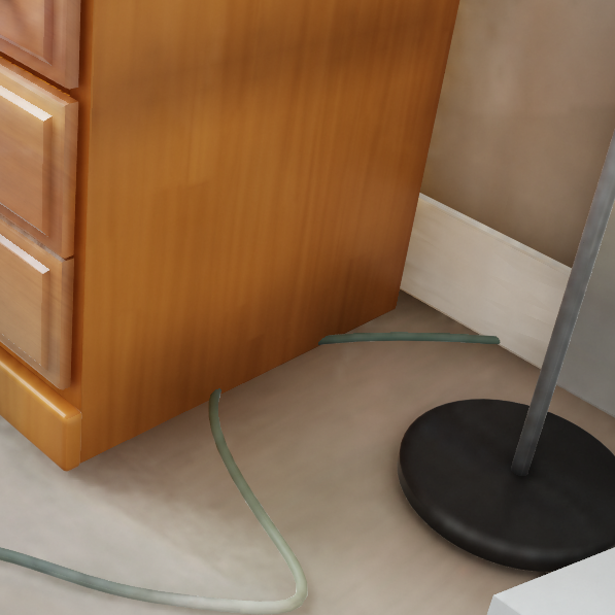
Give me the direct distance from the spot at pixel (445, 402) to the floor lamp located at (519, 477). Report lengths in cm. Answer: 16.5
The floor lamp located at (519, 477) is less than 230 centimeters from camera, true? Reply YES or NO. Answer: YES.
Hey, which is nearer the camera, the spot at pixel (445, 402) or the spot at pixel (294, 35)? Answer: spot at pixel (294, 35)
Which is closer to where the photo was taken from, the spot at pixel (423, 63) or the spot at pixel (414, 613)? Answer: spot at pixel (414, 613)
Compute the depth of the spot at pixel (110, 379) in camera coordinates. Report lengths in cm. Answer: 105.4
